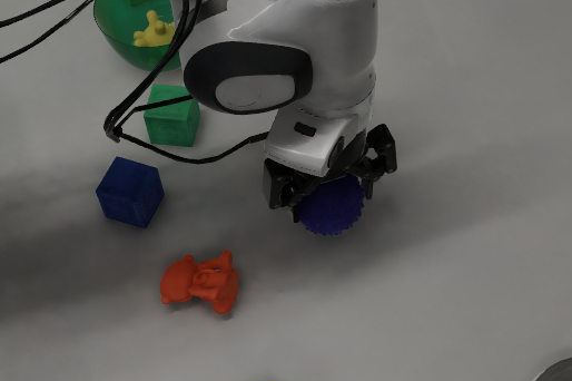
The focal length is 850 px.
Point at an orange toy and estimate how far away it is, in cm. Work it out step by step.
Pixel: (195, 281)
Edge pixels: (162, 277), (238, 282)
Apparent size = √((238 - 162)² + (282 - 277)²) = 76 px
Real size ≈ 8.3 cm
Distance from the camera = focal length · real size / apparent size = 850 · 8.3 / 76 = 92.8 cm
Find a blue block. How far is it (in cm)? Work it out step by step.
Pixel: (141, 192)
Edge pixels: (100, 183), (161, 201)
Apparent size = √((161 - 100)² + (201 - 183)²) = 64 px
Real size ≈ 7.7 cm
Distance from the camera = focal length · real size / apparent size = 850 · 7.7 / 64 = 102.3 cm
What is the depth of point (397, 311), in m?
0.96
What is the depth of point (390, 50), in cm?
117.8
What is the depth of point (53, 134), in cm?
108.2
